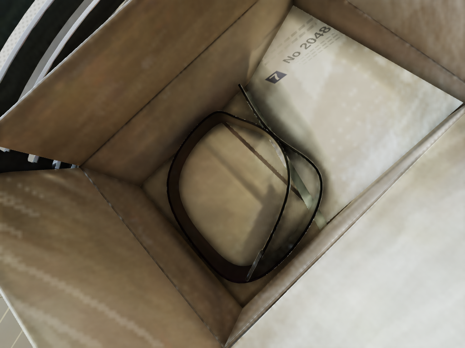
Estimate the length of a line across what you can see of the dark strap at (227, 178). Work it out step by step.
True size ≈ 19.7 cm
Edges: (188, 135), (293, 249)
Size in pixels = sqrt((293 - 188)^2 + (249 - 135)^2) = 155 px
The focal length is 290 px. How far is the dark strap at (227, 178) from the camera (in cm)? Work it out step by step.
Depth = focal length * true size / size in pixels = 290 * 19.7 / 155 = 36.9 cm
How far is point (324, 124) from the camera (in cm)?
33.9
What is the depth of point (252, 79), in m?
0.399
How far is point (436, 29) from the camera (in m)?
0.237
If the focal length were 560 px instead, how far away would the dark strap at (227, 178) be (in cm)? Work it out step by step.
Depth = focal length * true size / size in pixels = 560 * 19.7 / 155 = 71.2 cm
